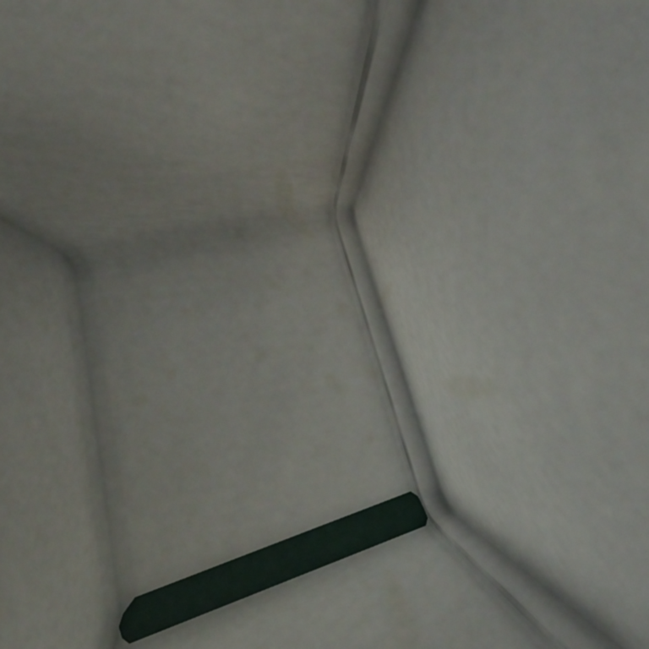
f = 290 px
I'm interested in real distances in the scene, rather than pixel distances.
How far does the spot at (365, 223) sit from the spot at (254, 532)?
178 millimetres
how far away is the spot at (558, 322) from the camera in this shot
68 millimetres
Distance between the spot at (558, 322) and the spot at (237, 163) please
135 millimetres
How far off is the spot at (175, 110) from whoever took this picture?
101 millimetres
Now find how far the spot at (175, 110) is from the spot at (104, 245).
97 millimetres
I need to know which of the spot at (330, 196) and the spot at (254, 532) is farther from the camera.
The spot at (330, 196)
